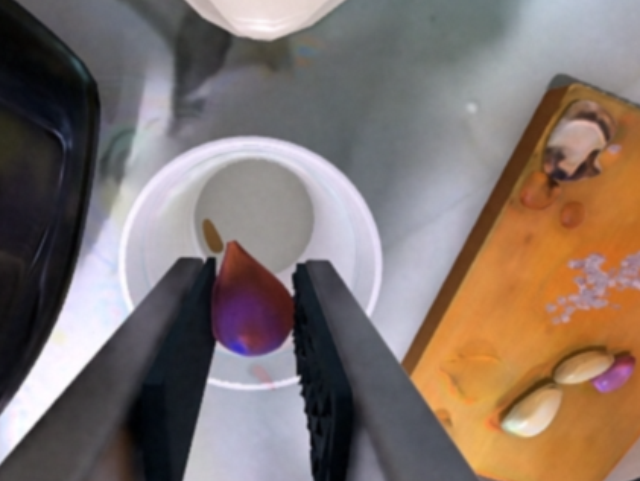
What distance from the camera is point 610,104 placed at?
0.585ft

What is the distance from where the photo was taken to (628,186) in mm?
188

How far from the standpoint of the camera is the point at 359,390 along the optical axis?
4.1 cm

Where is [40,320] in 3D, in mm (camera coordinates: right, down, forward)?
(-94, 27, 116)

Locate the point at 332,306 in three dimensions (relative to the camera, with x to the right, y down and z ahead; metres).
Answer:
(0.001, 0.011, 0.064)

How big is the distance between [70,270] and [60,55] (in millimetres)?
59

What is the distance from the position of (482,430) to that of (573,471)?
2.48 inches

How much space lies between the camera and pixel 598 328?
0.203 m

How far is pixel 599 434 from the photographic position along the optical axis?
21.9 cm

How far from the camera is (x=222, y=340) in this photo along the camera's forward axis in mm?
81

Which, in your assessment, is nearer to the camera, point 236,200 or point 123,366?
point 123,366

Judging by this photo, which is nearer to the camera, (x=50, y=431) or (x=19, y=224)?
(x=50, y=431)

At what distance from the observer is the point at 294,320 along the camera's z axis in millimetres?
81

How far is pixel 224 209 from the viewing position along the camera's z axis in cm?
17.2

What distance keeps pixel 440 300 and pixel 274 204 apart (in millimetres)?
93

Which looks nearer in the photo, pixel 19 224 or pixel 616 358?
pixel 19 224

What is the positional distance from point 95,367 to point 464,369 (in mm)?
190

